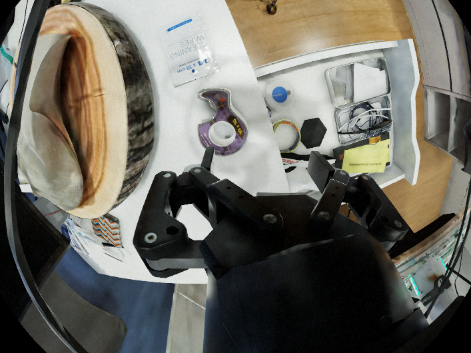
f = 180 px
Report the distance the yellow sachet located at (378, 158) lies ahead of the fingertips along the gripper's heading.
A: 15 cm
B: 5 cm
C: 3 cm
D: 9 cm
A
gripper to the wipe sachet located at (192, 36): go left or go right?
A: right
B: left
B
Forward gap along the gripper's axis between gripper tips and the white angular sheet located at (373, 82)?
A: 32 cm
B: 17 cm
B
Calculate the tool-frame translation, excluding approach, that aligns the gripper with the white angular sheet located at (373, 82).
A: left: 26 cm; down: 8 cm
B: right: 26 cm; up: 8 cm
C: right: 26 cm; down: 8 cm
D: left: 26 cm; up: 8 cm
B
